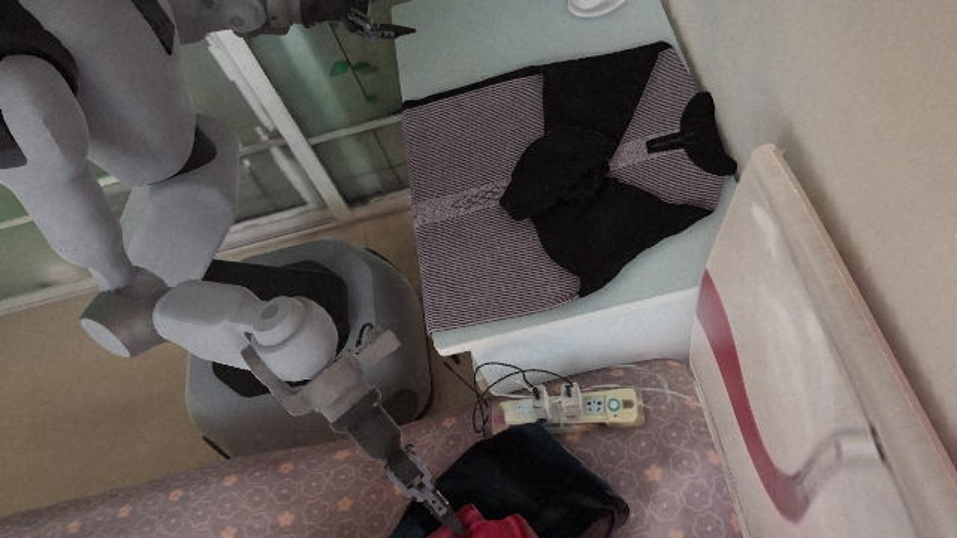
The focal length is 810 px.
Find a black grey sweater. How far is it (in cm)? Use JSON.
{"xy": [509, 190], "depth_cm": 129.2}
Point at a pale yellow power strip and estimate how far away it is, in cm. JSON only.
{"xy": [622, 399], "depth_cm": 127.1}
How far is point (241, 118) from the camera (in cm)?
194.5
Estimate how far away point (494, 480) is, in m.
1.23
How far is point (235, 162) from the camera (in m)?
1.35
